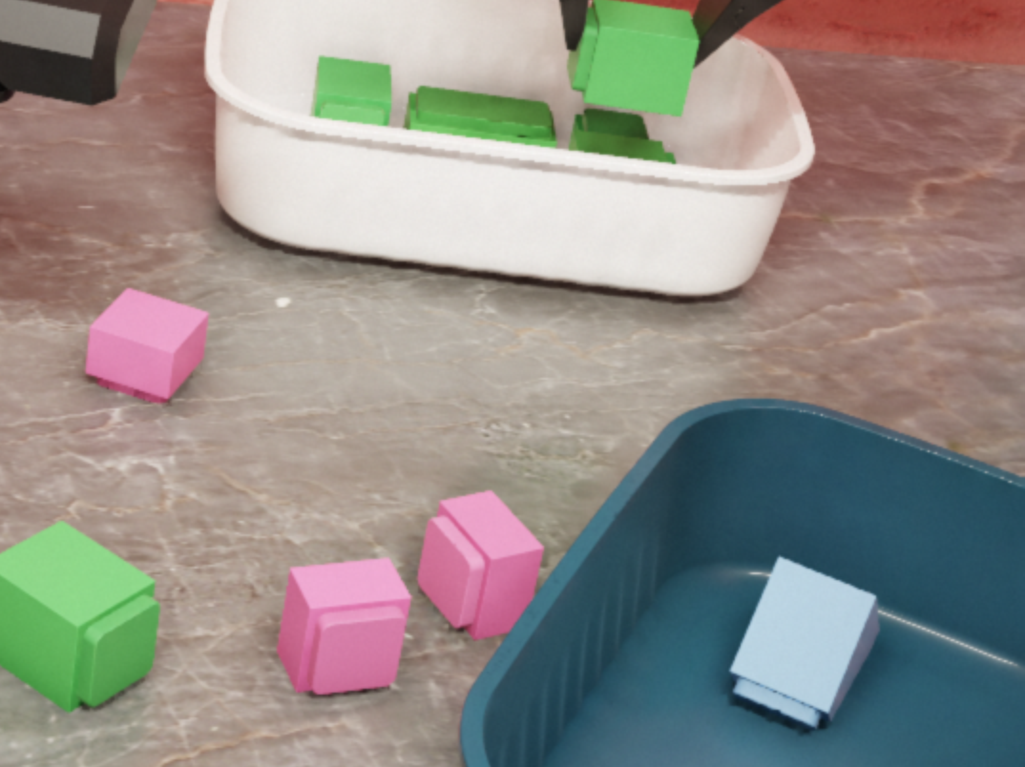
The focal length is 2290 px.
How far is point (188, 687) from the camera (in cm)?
66.9
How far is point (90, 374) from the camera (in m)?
0.797
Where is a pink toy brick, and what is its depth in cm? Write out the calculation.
Location: (168, 338)
Endpoints: (130, 394), (160, 297)
Apparent span = sqrt((160 - 130)**2 + (394 - 297)**2) = 102 px
Physical span ~ 3.7 cm
Distance = focal length * physical span / apparent span = 2290 * 3.7 / 102 = 83.1 cm
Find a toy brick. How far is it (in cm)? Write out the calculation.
Location: (789, 634)
Endpoints: (776, 715), (834, 580)
Apparent span = sqrt((834 - 776)**2 + (715 - 580)**2) = 147 px
Physical span ~ 4.4 cm
Distance = focal length * physical span / apparent span = 2290 * 4.4 / 147 = 68.5 cm
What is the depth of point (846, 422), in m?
0.728
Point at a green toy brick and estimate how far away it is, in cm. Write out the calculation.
Location: (640, 69)
Endpoints: (576, 48), (692, 65)
Apparent span = sqrt((692 - 576)**2 + (65 - 48)**2) = 117 px
Physical span ~ 4.4 cm
Distance = focal length * physical span / apparent span = 2290 * 4.4 / 117 = 86.1 cm
